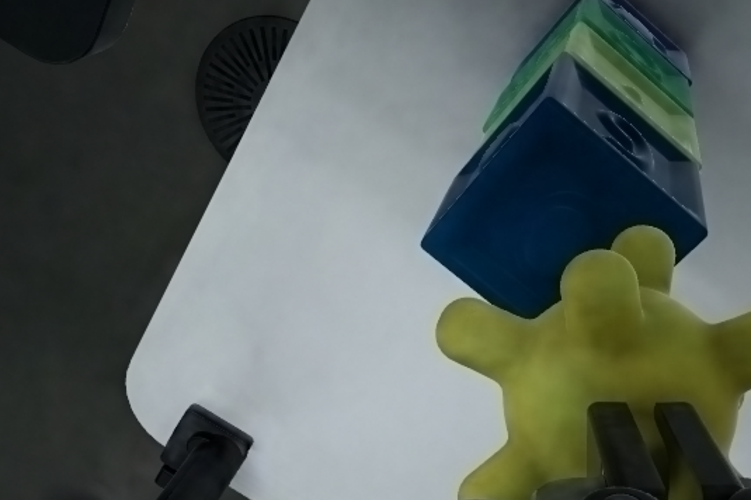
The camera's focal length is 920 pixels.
(1) Fingertips to the green block at (663, 79): how far?
Solution: Around 220 millimetres to the green block at (663, 79).
